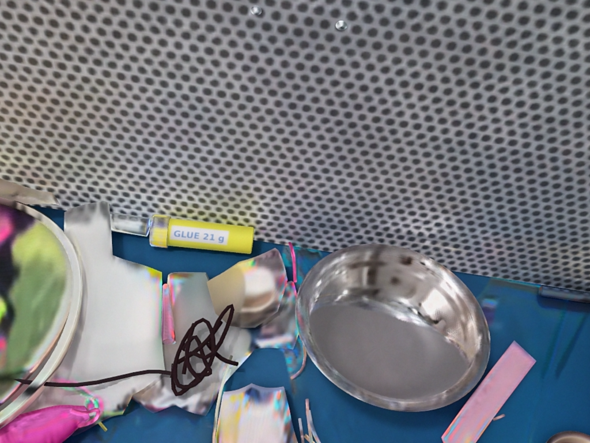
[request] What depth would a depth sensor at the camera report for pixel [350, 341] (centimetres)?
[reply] about 57.7 centimeters
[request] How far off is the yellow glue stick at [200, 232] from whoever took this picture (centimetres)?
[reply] about 59.5 centimeters
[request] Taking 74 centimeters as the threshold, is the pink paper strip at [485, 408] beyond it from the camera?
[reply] no
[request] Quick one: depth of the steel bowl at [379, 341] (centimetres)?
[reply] about 58.1 centimeters
